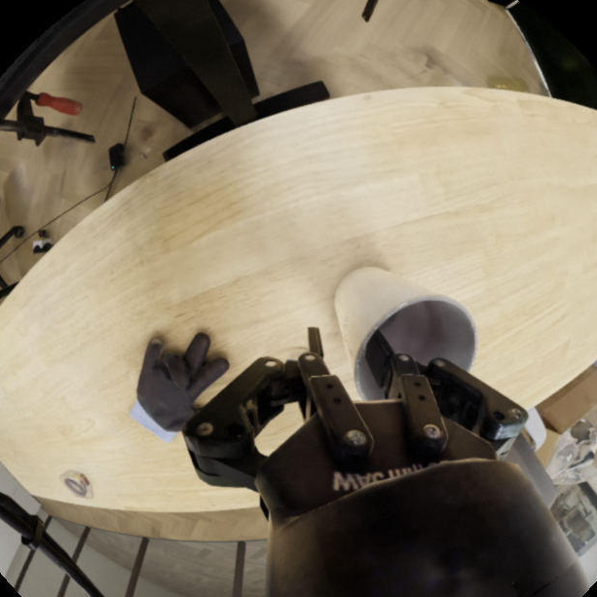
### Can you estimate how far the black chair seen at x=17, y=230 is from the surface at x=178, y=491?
approximately 1396 millimetres

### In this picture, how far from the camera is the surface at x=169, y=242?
approximately 243 millimetres

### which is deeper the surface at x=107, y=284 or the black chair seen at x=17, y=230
the black chair seen at x=17, y=230

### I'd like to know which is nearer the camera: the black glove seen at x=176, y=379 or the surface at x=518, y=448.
the black glove seen at x=176, y=379

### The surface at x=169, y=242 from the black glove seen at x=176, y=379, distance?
approximately 142 millimetres

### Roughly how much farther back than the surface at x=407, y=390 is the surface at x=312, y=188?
approximately 142 millimetres

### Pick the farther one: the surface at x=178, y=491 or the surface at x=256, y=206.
the surface at x=178, y=491

